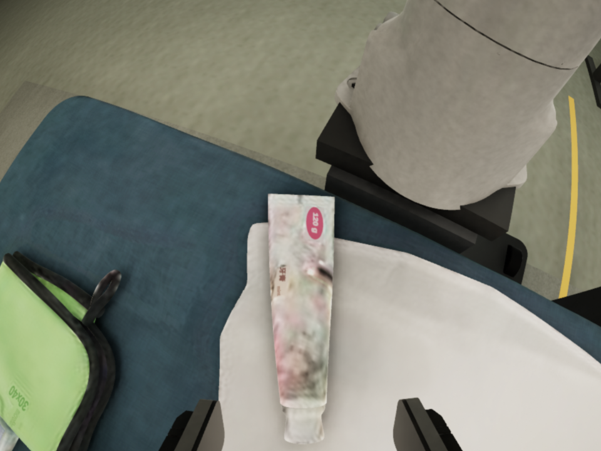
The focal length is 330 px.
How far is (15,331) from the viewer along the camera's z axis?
19.2 cm

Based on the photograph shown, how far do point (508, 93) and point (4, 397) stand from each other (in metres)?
0.422

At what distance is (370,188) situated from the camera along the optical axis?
0.875 feet

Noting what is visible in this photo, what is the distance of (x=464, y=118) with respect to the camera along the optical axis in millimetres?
162

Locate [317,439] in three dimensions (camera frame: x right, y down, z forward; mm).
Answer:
(11, 133, 175)

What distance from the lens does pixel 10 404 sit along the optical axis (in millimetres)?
170

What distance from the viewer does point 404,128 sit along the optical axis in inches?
7.90

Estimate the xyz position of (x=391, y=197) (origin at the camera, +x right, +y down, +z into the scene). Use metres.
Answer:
(0.075, -0.023, 0.264)

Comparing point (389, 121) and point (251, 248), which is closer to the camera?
point (389, 121)

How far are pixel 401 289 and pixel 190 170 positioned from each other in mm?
199

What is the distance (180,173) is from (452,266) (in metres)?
0.240

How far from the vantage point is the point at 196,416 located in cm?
9.3

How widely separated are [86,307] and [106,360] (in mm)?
46

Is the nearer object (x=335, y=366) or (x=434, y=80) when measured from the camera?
(x=434, y=80)

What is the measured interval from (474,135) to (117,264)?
27.7 cm

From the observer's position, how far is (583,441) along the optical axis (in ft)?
0.581

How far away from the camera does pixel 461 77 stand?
0.143m

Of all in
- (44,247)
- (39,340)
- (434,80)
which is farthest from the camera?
(44,247)

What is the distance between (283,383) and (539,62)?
0.227 metres

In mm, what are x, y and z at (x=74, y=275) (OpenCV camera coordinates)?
(-197, 44, 237)

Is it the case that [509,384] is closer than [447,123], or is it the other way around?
[447,123]

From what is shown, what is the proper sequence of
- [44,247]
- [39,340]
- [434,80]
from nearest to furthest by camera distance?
[434,80] → [39,340] → [44,247]

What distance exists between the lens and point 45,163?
27.8 centimetres
